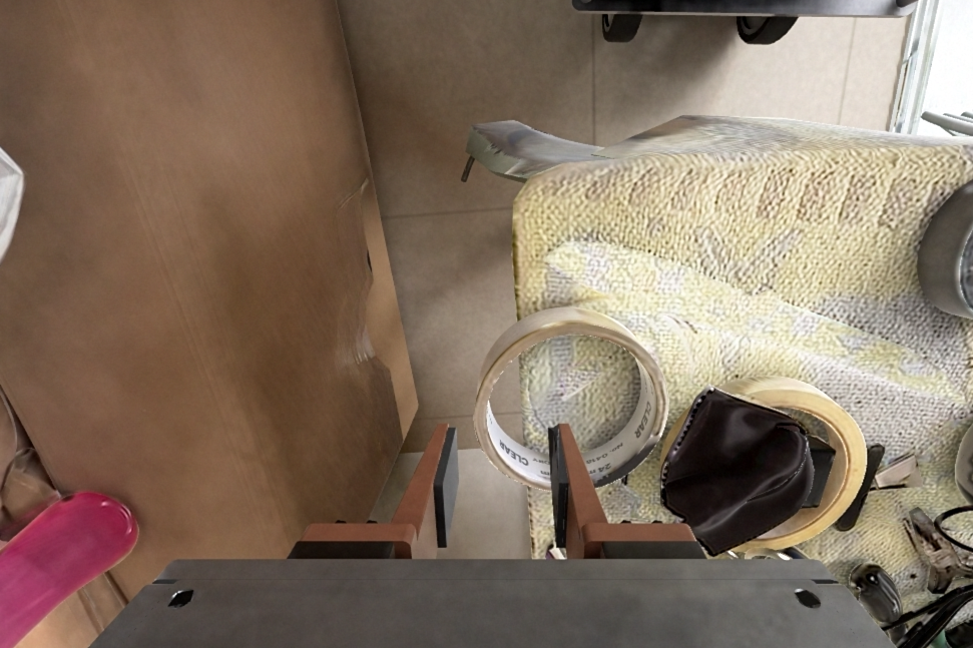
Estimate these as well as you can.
Input: How much space is there between your fingertips and the black cloth at [712, 468], in cm?
Output: 11.9
Input: Does pixel [141, 215] lie closer than 16 cm to the tips of the claw?
Output: no
Input: If I wanted my jaws lined up with the small flat scrap at [900, 477], how far would I slide sideways, in cm?
Output: 22.7 right
Input: In a straight line, how far is the clear tape roll at [520, 464] from the fingertips, in cm?
Output: 6.2
